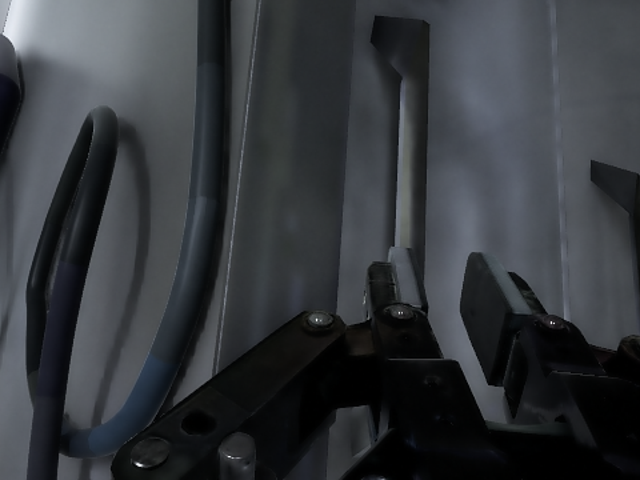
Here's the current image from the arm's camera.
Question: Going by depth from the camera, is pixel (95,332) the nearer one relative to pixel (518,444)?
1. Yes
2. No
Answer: 2.

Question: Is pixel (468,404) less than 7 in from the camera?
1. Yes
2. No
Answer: 1.

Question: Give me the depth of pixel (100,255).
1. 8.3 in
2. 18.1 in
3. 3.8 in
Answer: 1.

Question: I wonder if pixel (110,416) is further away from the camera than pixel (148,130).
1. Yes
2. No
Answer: 2.

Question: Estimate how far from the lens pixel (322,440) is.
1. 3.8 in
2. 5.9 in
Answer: 2.

